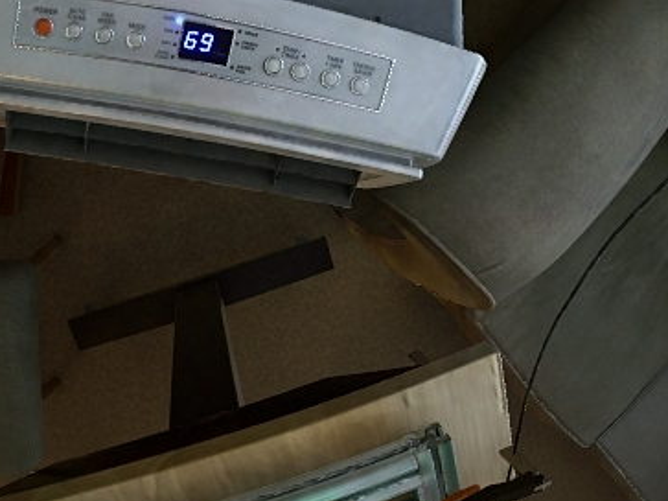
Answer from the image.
From where the picture was taken, the spot at pixel 23,251 is about 119.2 cm away.
The depth of the sofa at 567,151 is 67.2 cm.
Comparing the spot at pixel 282,468 and the spot at pixel 652,347, the more distant object is the spot at pixel 652,347.
